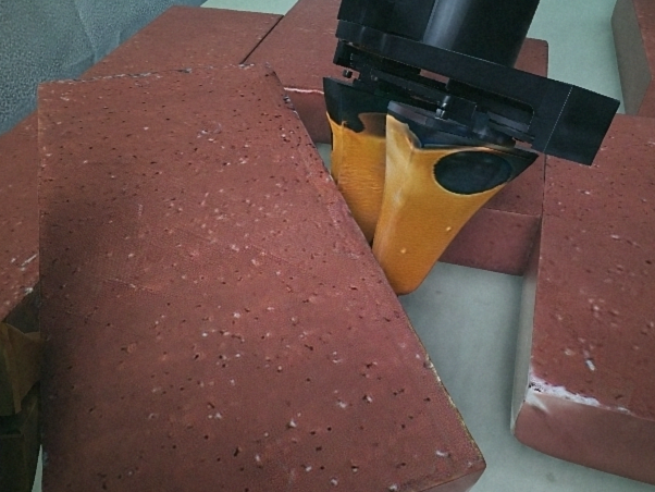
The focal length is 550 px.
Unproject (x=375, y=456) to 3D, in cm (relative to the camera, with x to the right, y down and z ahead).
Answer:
(1.4, 6.1, 16.1)

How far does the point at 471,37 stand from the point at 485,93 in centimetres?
2.1

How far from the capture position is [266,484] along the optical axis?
153mm

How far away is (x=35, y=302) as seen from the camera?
0.929 feet

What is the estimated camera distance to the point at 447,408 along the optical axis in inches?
6.81

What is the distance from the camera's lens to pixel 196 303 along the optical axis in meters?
0.192

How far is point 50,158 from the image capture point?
0.778ft

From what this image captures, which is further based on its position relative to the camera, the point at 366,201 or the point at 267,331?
the point at 366,201

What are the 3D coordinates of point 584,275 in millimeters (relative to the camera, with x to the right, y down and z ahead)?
(127, 15, 273)

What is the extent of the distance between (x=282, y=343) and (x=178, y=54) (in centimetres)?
35.9

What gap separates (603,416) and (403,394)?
0.344ft

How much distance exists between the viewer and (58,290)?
191mm

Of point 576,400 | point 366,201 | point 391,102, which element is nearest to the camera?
point 391,102

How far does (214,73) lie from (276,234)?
4.86 inches

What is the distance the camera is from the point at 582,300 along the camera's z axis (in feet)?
0.858

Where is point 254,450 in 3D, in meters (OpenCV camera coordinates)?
(-0.021, 0.058, 0.159)

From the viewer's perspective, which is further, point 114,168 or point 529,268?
point 529,268

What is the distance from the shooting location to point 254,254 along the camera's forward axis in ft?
0.689

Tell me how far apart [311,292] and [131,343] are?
0.207 feet

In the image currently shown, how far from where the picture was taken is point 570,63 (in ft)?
1.758

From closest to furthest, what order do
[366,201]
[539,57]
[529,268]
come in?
[366,201] → [529,268] → [539,57]

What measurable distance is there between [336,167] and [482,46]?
0.277 feet

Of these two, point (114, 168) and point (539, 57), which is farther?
point (539, 57)
